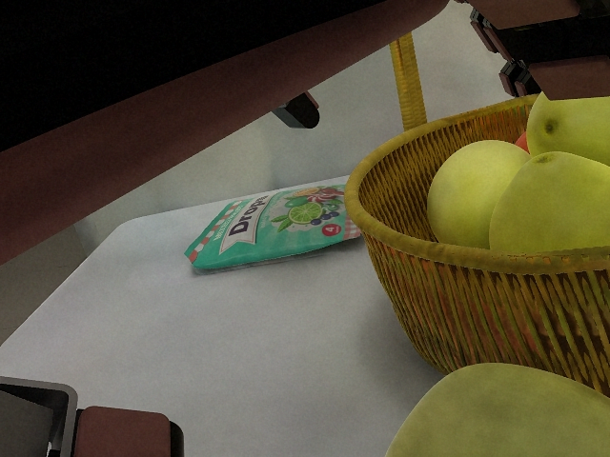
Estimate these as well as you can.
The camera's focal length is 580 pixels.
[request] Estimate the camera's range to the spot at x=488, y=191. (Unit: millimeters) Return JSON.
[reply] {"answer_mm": 319}
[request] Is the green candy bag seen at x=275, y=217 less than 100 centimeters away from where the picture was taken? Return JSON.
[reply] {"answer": true}
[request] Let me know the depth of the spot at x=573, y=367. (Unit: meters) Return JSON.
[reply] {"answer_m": 0.223}
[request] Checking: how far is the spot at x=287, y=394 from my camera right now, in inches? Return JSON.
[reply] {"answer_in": 11.7}
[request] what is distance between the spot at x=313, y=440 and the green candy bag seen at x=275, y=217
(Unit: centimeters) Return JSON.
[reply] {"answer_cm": 24.5}
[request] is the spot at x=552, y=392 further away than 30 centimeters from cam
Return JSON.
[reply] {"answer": false}
